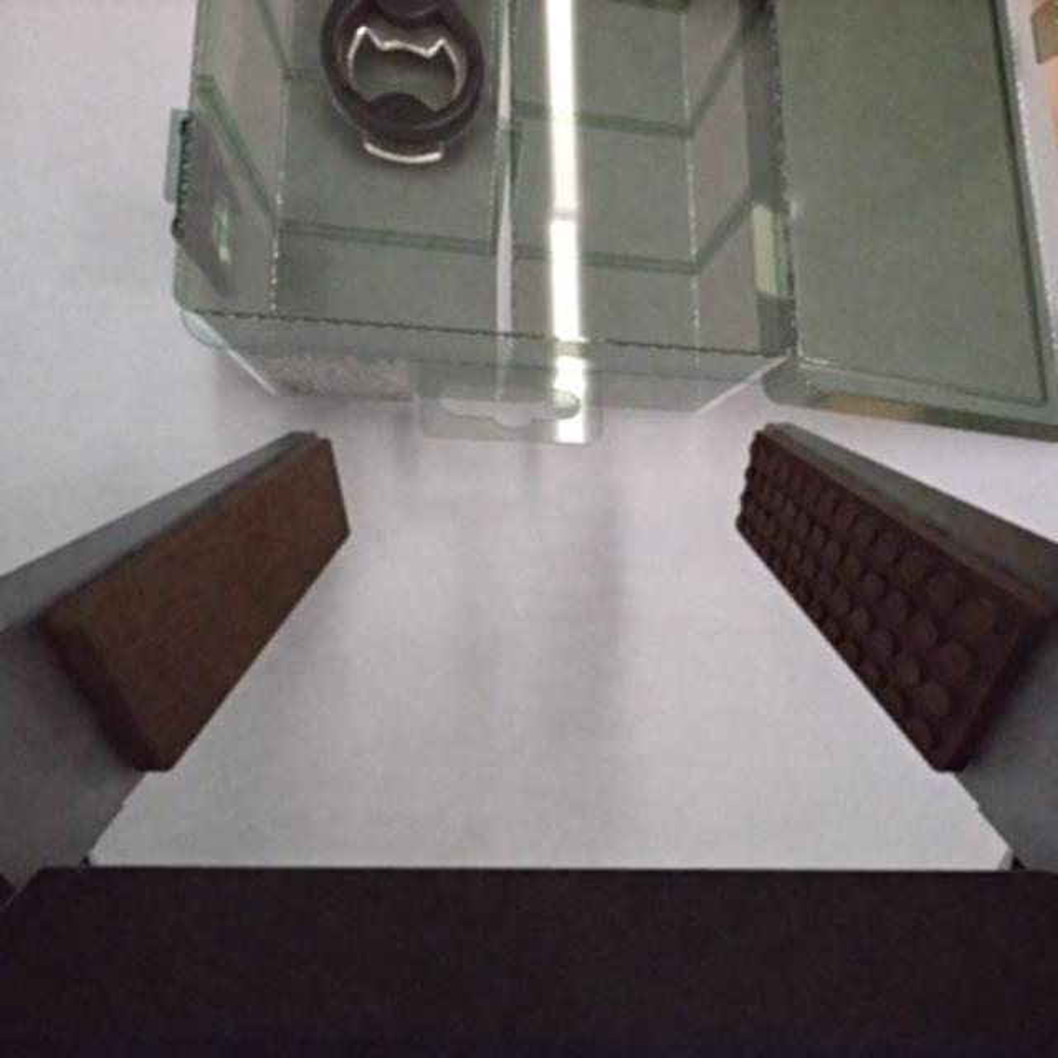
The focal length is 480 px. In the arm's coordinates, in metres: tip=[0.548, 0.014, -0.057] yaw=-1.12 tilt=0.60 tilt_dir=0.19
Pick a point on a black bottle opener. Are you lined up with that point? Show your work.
Black bottle opener: at (347, 22)
Spot straight below the gripper: (516, 495)
Error right in the image ≈ -0.049 m
Error up in the image ≈ 0.131 m
Image right, in the arm's axes = (cos(yaw), sin(yaw)) = (cos(-1.12), sin(-1.12)) = (0.436, -0.900)
Image up, in the arm's axes = (-sin(yaw), cos(yaw)) = (0.900, 0.436)
Move = error right × image right + error up × image up = -0.049 × (0.436, -0.900) + 0.131 × (0.900, 0.436) = (0.097, 0.101) m
Target = tip + move = (0.548, 0.014) + (0.097, 0.101) = (0.645, 0.115) m
Length of the move = √(0.097² + 0.101²) = 0.140 m
Lined up (within 0.02 m)? 0.140 ≥ 0.02, so no
